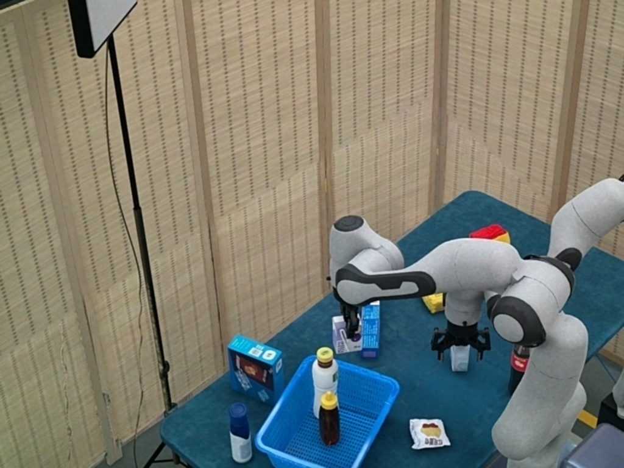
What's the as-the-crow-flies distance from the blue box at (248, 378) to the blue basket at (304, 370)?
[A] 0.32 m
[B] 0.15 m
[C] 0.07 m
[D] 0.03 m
B

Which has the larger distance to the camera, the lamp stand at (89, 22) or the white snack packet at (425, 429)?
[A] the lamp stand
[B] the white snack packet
B

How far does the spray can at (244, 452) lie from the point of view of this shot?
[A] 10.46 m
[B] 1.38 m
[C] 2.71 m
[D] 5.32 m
C

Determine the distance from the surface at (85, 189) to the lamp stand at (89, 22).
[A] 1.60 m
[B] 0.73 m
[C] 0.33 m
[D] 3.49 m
B

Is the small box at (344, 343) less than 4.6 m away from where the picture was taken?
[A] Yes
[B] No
A

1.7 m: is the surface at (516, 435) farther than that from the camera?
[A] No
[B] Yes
B

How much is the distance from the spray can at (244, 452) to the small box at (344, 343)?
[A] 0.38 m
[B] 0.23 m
A

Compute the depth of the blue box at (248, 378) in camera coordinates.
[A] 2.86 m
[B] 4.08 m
A

